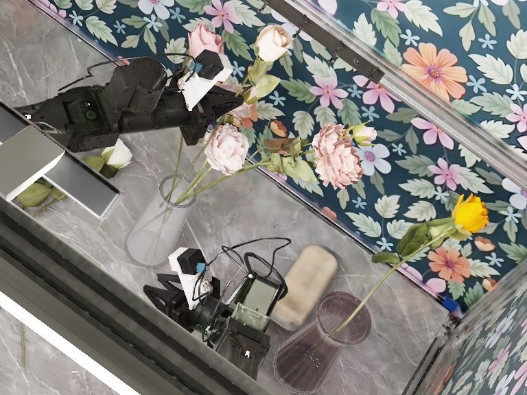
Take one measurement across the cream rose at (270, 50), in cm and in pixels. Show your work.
Physical span ≈ 10.8 cm
Edges: (255, 94), (280, 25)
Span in pixels = √((280 − 255)² + (94 − 25)²) = 73 px
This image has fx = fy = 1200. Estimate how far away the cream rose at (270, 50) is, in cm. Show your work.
Depth = focal length × physical span ÷ span in pixels = 1200 × 10.8 ÷ 73 = 177.5 cm
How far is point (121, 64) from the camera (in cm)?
239.4
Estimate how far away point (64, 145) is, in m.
1.682
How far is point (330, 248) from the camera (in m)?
2.309
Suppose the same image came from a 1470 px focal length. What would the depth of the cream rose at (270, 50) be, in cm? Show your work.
Depth = focal length × physical span ÷ span in pixels = 1470 × 10.8 ÷ 73 = 217.5 cm
